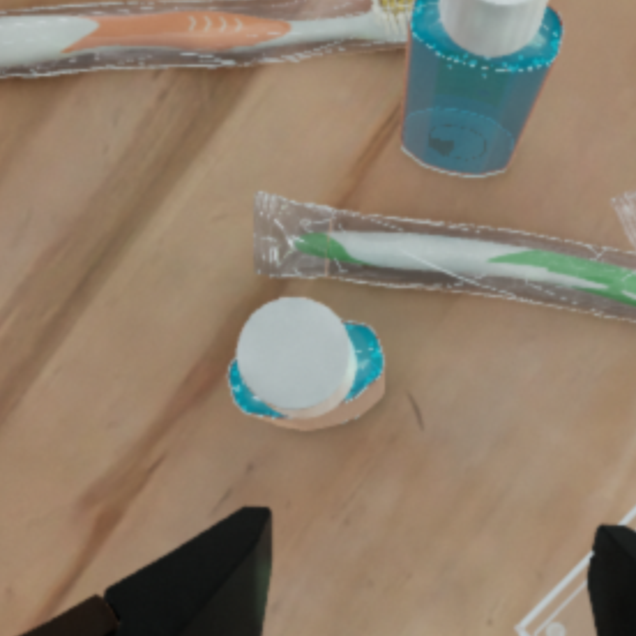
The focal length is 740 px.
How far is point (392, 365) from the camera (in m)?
0.230
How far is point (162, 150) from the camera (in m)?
0.233
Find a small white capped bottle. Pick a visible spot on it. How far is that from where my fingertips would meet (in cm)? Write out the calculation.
Where the fingertips would meet: pixel (436, 557), depth ≈ 10.8 cm
Small white capped bottle: pixel (466, 116), depth ≈ 19.3 cm
Ahead = object depth - fingertip depth = 19.3 - 10.8 = 8.5 cm
Right of the fingertips ≈ 1.5 cm
Down from the fingertips ≈ -10.0 cm
Distance = sqrt(ahead^2 + right^2 + down^2) = sqrt(8.5^2 + 1.5^2 + (-10.0)^2) = 13.2 cm
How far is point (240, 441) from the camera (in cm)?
22.9
